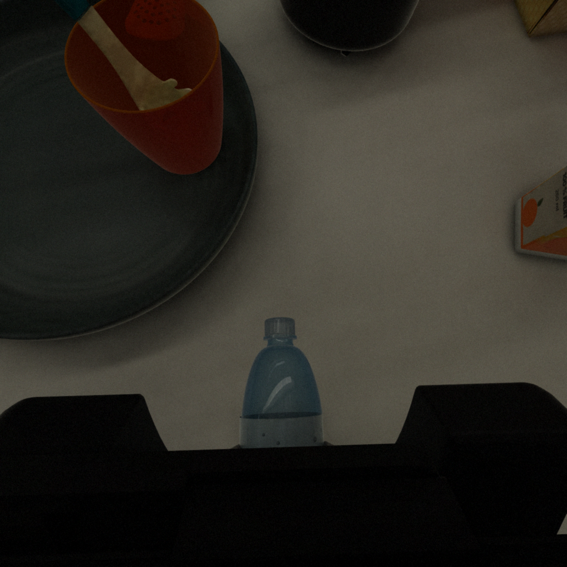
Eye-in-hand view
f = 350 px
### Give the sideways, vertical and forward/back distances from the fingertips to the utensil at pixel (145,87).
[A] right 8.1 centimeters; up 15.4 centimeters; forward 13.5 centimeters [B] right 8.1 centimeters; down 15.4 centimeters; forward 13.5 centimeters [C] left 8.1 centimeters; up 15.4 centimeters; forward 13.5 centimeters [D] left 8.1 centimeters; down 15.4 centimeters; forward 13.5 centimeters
[C]

